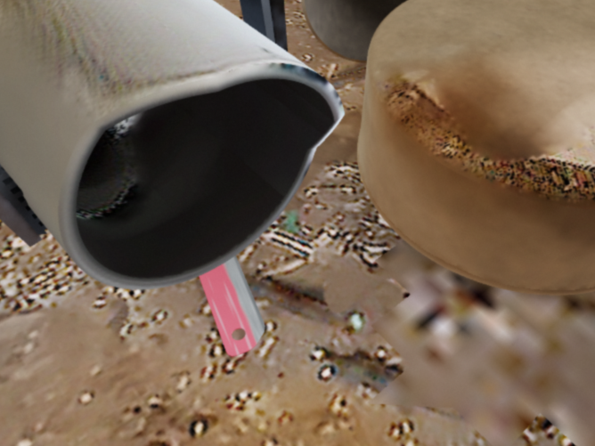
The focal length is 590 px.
**what depth is the short wide pipe at (149, 143) at
Answer in millimeters. Reply in plain English.**
I'd say 235 millimeters.

**How far does the red strip at (244, 312) sit from the short wide pipe at (149, 143)? Answer in millimeters. Reply in plain English.**
Roughly 83 millimeters in a straight line.

**If you measured from the camera, would the spot at pixel (55, 11) or the spot at pixel (418, 238) be closer? Reply in plain English.**
The spot at pixel (55, 11), it seems.

**How far is the red strip at (244, 312) from me, looking through this camera? Answer in millimeters. Reply in plain English.**
268 millimeters, roughly.

